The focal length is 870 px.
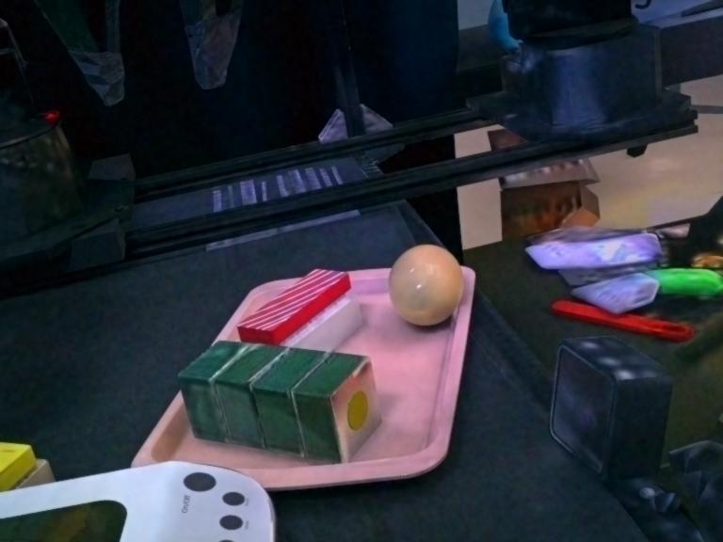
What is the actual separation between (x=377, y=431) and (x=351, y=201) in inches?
13.75

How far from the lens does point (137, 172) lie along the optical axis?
94.9 cm

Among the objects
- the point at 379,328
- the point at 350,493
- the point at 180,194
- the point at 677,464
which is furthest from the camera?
the point at 180,194

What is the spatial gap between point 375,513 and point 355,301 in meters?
0.17

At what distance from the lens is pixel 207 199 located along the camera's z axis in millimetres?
844

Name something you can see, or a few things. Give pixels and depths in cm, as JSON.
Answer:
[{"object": "whitish angular wedge", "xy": [645, 287], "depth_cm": 98.8}, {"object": "egg", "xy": [428, 276], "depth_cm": 48.2}, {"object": "red toy knife", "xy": [650, 326], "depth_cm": 94.6}, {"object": "dark green block", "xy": [195, 375], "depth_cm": 41.7}]

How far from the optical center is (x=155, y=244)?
71.8 cm

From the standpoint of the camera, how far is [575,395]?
362 millimetres

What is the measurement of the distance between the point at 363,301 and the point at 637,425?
9.54 inches

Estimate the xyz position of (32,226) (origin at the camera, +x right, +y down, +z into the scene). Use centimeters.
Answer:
(-25.6, -3.5, 67.8)

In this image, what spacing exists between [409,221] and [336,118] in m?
0.23

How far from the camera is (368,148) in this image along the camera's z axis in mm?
895

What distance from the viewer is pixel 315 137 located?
0.93 metres

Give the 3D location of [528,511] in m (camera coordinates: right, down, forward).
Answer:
(0.067, 0.096, 0.348)

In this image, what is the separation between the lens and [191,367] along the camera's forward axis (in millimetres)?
426

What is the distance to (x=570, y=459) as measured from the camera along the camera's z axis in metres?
0.37

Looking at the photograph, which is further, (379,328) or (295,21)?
(295,21)

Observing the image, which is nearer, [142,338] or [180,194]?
[142,338]
